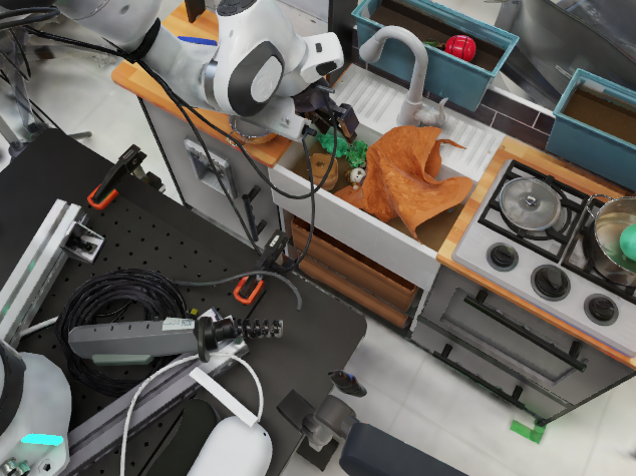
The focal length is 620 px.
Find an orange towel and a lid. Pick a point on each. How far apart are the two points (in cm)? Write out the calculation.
Orange towel: at (411, 171), depth: about 107.6 cm
Lid: at (544, 203), depth: about 100.3 cm
Difference across the image: about 20.9 cm
Depth difference = 107.6 - 100.3 = 7.3 cm
Straight-line distance = sqrt(difference across the image^2 + depth difference^2) = sqrt(20.9^2 + 7.3^2) = 22.1 cm
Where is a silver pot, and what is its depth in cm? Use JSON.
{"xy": [630, 212], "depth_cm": 97.0}
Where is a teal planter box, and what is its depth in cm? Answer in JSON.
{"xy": [613, 119], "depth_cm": 97.5}
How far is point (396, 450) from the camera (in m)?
0.46
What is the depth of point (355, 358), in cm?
148.4
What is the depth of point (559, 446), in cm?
136.7
